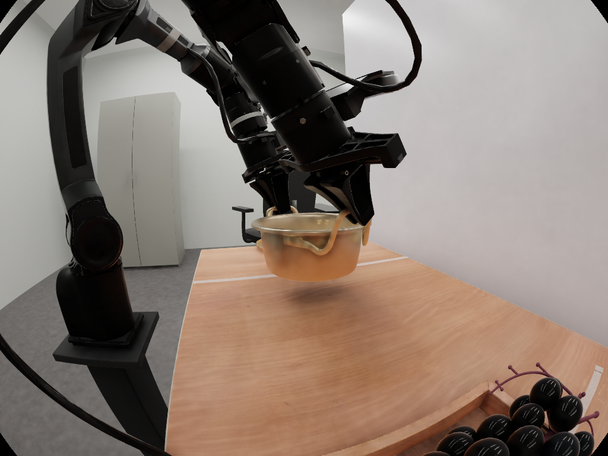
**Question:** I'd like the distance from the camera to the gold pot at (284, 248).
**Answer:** 29 cm

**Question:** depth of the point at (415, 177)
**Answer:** 49 cm

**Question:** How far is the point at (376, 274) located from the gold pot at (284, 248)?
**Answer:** 22 cm

